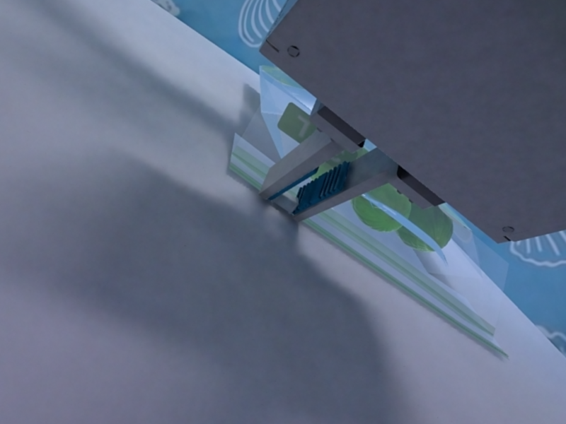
The distance between the lens and the spot at (333,401) is 6 inches.
By my estimate, the spot at (421,144) is 6 inches from the camera.
Comparing how far the spot at (453,383) and the spot at (86,198) are from the camera, the nearer is the spot at (86,198).
The distance from the camera to the spot at (449,421) is 8 inches.
Measured from the camera, the farther of the spot at (397,401) and the spot at (467,87) is the spot at (397,401).
